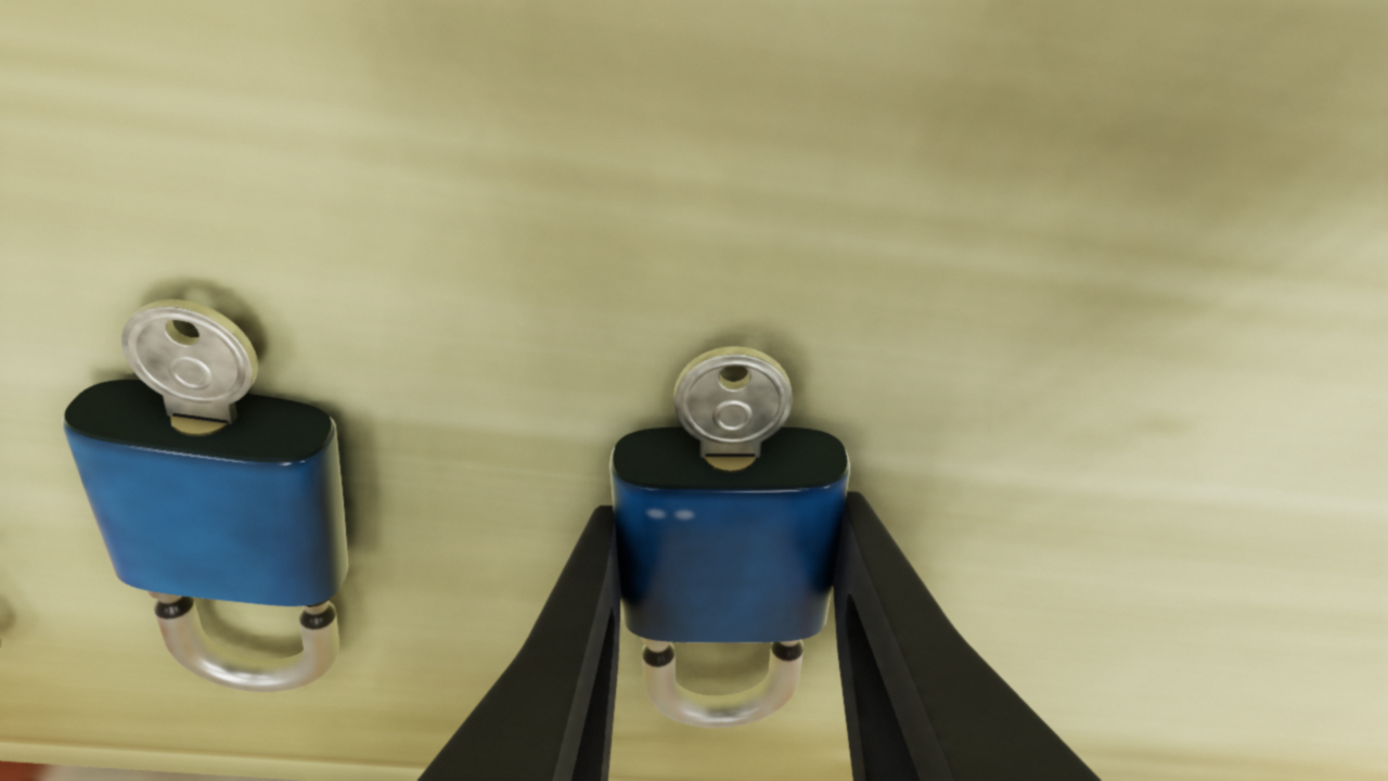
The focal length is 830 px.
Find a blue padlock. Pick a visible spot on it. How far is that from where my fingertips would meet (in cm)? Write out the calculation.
Where the fingertips would meet: at (726, 520), depth ~ 13.2 cm
Blue padlock: at (722, 565), depth ~ 12.3 cm
Forward = object depth - fingertip depth = 12.3 - 13.2 = -0.9 cm
Right of the fingertips ~ -0.1 cm
Down from the fingertips ~ 0.5 cm
Straight-line distance = sqrt(forward**2 + right**2 + down**2) = sqrt((-0.9)**2 + (-0.1)**2 + 0.5**2) = 1.0 cm
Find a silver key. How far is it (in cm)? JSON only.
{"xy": [151, 346], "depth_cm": 10.7}
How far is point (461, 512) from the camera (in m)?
0.138
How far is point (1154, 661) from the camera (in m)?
0.166
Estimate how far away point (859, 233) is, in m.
0.106
